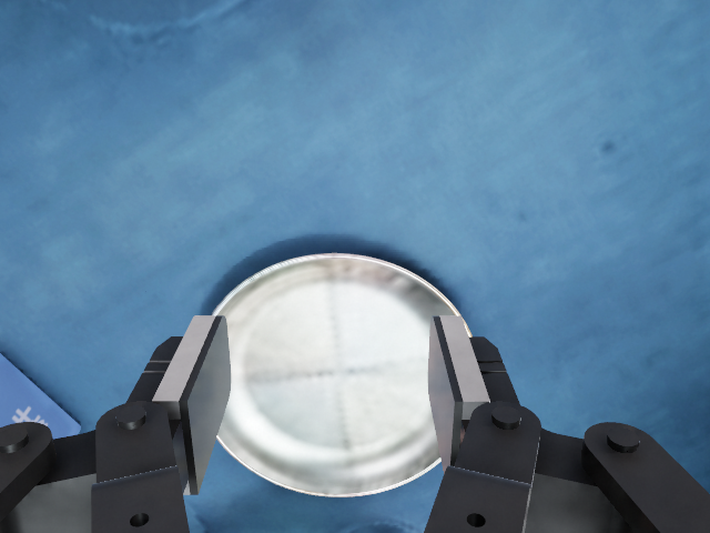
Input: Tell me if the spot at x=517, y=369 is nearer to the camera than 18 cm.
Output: no
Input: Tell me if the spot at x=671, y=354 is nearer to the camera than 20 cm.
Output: no
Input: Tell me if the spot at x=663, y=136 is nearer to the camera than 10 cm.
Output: no
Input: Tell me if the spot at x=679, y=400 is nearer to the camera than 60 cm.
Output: yes
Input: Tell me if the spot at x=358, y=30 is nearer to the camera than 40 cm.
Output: yes
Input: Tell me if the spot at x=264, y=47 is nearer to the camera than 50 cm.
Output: yes
